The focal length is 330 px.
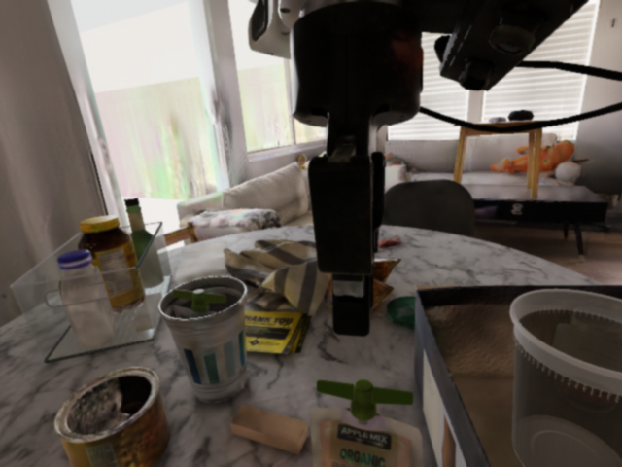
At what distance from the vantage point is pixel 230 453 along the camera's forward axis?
12.73 inches

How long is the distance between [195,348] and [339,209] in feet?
0.901

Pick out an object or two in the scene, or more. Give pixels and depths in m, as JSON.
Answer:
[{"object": "flat yellow rectangle", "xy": [272, 334], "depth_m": 0.498}, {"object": "clear bin", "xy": [115, 329], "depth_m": 0.488}, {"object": "open can", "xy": [127, 431], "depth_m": 0.293}, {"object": "clear cup", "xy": [587, 404], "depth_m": 0.220}, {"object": "wooden block", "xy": [261, 424], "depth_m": 0.334}]

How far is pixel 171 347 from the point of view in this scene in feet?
1.609

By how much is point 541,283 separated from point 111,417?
67.0cm

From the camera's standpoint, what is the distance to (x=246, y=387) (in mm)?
404

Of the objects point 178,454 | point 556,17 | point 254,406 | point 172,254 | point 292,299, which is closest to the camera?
point 556,17

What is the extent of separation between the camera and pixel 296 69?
7.02 inches

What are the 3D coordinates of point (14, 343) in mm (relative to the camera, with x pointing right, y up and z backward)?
(-463, -172, -531)

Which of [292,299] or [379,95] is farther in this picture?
[292,299]

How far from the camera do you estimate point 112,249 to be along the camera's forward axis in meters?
0.555

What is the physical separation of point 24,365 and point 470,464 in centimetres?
57.3

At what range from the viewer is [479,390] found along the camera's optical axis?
1.207 ft

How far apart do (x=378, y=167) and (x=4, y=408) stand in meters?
0.518

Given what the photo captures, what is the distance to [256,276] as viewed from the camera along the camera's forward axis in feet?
2.026

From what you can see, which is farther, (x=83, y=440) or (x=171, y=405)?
(x=171, y=405)

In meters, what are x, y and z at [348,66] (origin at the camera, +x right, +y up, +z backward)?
(0.018, 0.080, -0.159)

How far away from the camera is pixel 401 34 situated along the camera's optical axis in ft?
0.528
